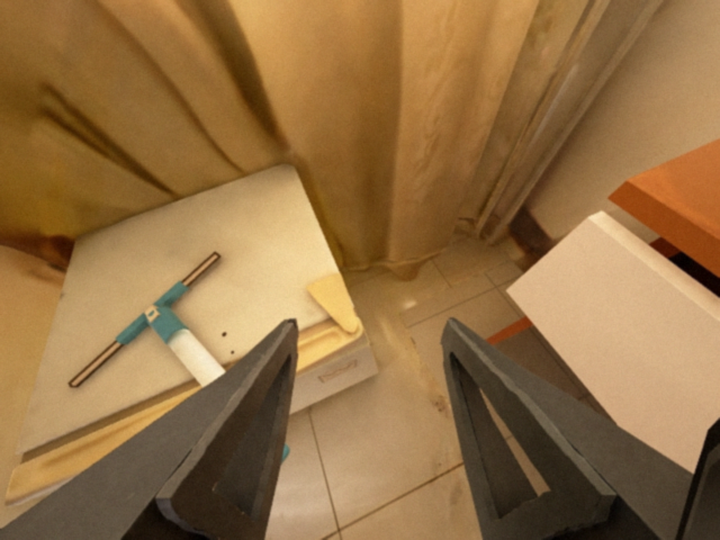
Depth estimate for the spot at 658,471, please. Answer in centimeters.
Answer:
3.9cm
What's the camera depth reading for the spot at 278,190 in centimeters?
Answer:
47.2cm
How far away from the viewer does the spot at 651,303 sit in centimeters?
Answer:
16.1cm
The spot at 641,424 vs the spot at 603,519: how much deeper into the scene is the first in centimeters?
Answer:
16.3cm
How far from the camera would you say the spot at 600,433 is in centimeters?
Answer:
4.6cm
